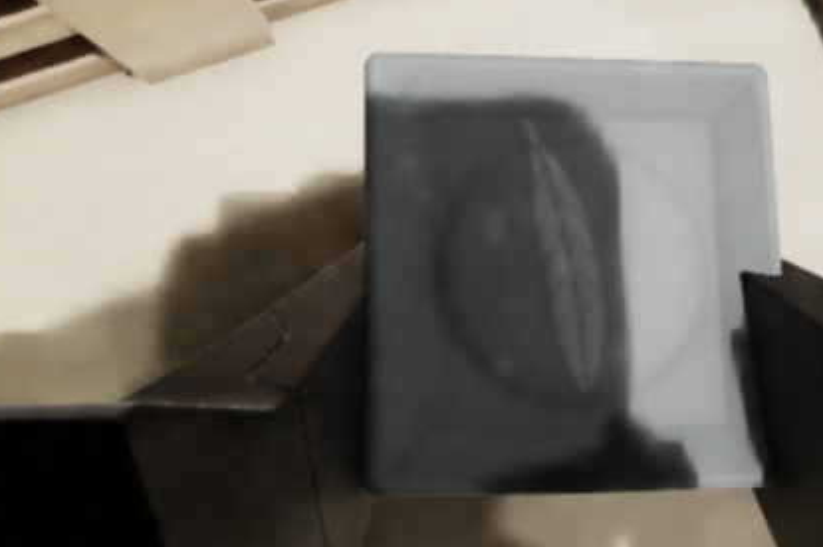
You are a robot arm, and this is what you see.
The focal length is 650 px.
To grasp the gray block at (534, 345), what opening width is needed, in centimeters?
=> 5cm
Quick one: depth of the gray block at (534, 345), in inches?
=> 3in
